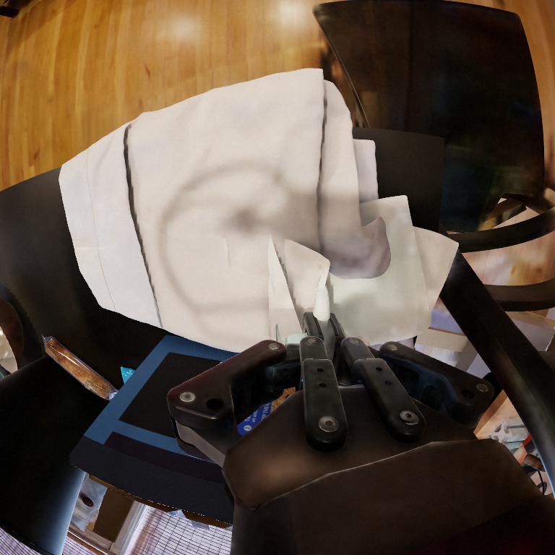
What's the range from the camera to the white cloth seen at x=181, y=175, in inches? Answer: 7.2
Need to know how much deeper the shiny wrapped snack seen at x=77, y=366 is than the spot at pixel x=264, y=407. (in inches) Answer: 4.8
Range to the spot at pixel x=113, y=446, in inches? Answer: 5.3
